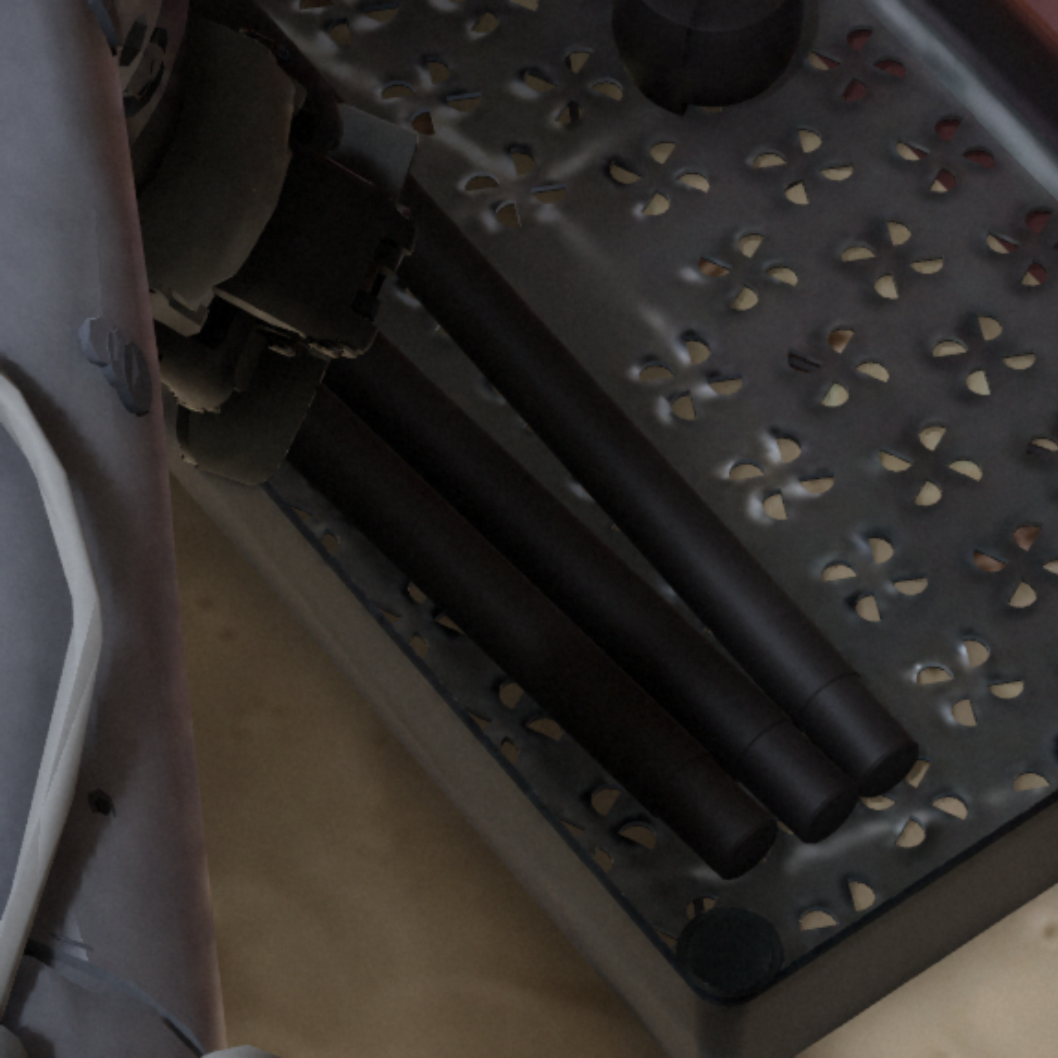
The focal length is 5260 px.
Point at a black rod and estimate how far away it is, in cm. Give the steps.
Pixel: (500, 340)
Edge pixels: (610, 517), (670, 464)
Apparent size = sqrt((670 - 610)^2 + (517 - 464)^2) = 80 px
Real size: about 1.4 cm
Depth = focal length * real size / apparent size = 5260 * 1.4 / 80 = 92.0 cm
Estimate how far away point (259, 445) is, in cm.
79.4
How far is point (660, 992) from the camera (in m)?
0.822
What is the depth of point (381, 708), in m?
0.868
